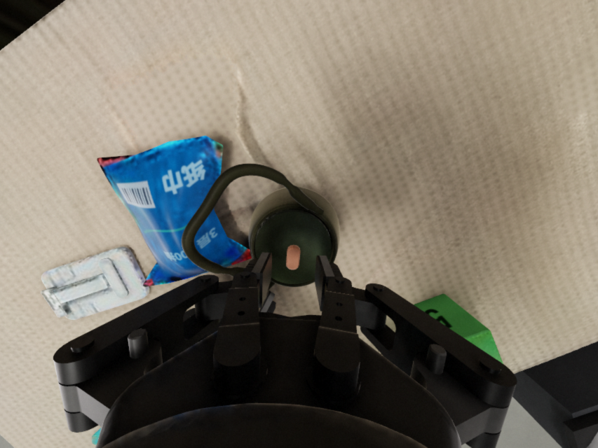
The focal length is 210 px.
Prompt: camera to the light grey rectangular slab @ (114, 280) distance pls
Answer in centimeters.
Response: 24.5 cm

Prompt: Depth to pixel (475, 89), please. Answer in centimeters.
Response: 21.3 cm

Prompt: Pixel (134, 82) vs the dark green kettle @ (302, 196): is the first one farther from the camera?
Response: Yes

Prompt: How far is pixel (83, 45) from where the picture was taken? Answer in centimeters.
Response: 20.3 cm

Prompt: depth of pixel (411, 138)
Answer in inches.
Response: 8.8 in

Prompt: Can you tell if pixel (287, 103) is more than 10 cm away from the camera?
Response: Yes

